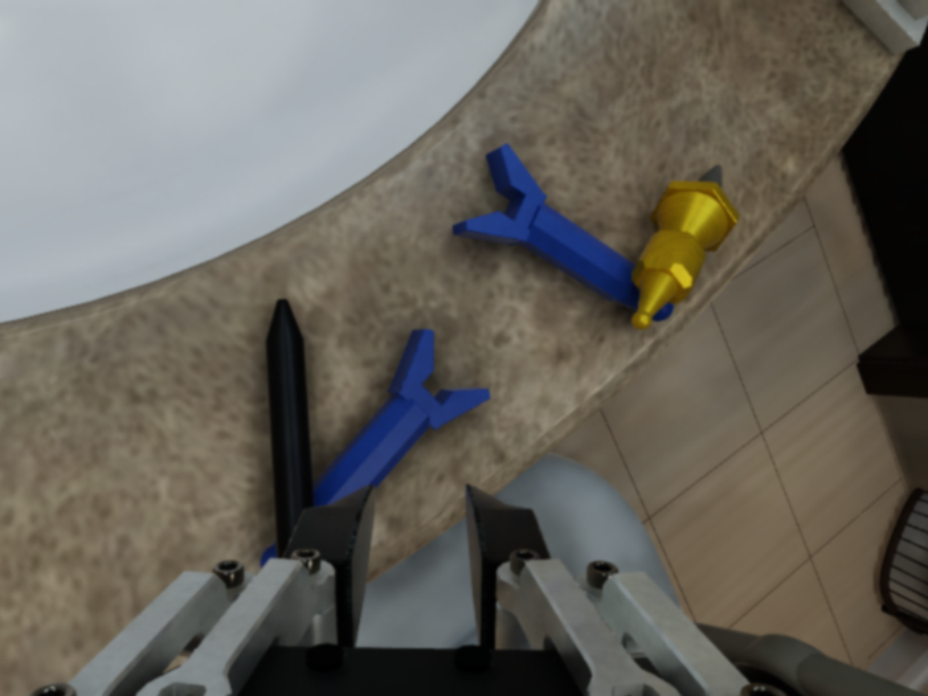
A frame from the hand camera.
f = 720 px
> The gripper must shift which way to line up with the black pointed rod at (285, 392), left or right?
left
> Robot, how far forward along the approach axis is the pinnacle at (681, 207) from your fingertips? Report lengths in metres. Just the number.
0.105
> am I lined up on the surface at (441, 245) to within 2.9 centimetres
No.
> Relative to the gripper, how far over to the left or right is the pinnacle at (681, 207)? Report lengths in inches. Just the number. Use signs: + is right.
3.9
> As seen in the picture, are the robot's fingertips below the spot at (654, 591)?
No.
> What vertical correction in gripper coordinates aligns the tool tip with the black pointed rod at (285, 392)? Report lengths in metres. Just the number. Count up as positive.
0.019
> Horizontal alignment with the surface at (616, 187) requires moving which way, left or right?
right
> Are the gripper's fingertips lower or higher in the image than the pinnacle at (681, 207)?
Lower.
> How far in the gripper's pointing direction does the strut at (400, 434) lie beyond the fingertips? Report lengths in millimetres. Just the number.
54
